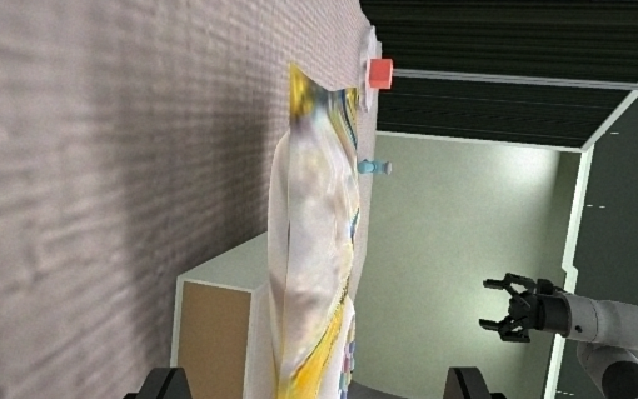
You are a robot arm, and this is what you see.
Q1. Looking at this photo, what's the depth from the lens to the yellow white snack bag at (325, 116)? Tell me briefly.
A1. 15.0cm.

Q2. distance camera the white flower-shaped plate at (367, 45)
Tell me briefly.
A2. Approximately 61.8cm.

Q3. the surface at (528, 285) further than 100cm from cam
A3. No

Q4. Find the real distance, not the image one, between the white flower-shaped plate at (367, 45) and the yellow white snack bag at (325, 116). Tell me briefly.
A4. Close to 54.6cm.

